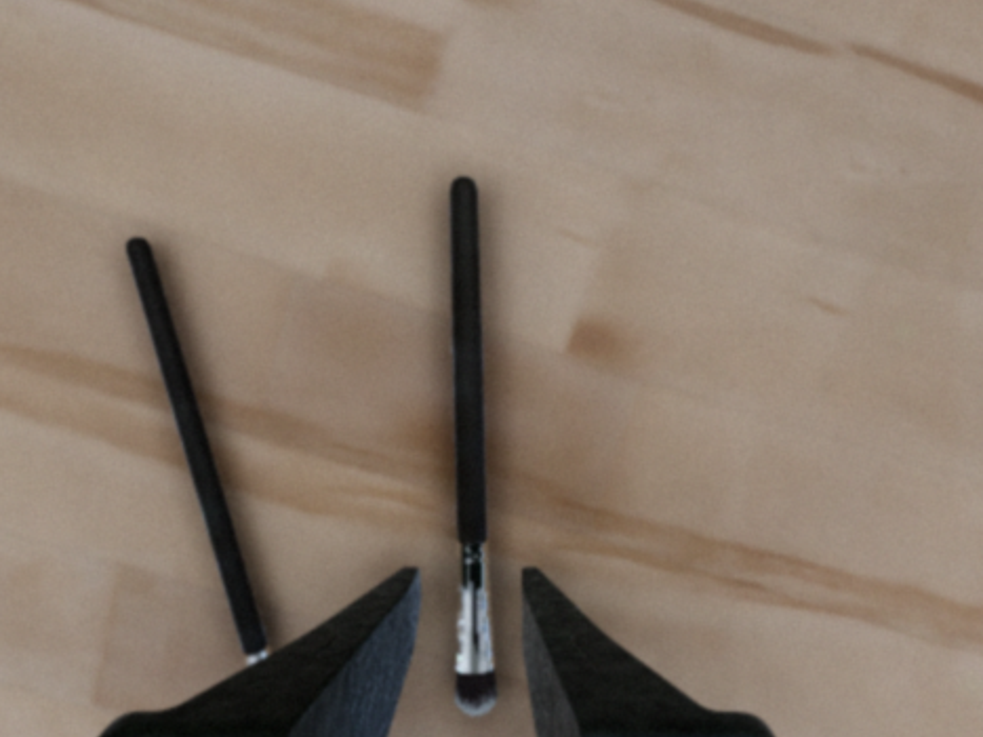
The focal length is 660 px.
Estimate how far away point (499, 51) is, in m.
0.151
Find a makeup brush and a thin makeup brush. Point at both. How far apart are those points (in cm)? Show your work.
Makeup brush: at (478, 641), depth ≈ 16.7 cm
Thin makeup brush: at (190, 434), depth ≈ 16.0 cm
Gap across the image ≈ 8.8 cm
Depth gap = 16.7 − 16.0 = 0.7 cm
Straight-line distance = √(gap across the image² + depth gap²) = √(8.8² + 0.7²) = 8.8 cm
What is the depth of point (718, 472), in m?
0.167
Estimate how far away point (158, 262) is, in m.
0.160
